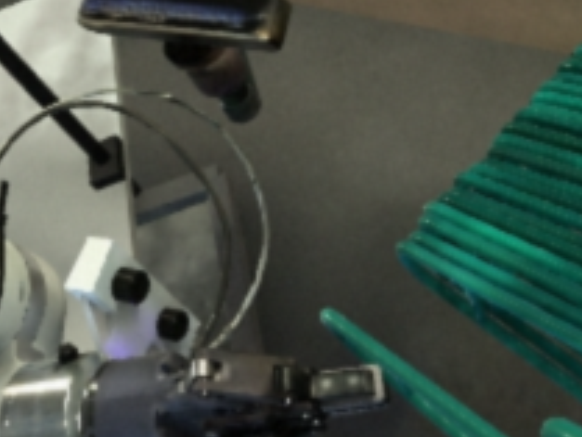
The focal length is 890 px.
Checking point (157, 377) against the green hanger at (460, 418), the one with less depth is the green hanger at (460, 418).
Straight-line distance, point (157, 377) to the green hanger at (460, 418): 7.7 inches.
Comparing how far point (20, 29) and point (118, 307) are from the camera, the nearer is point (118, 307).
The depth of point (59, 68) is 68.3 inches.
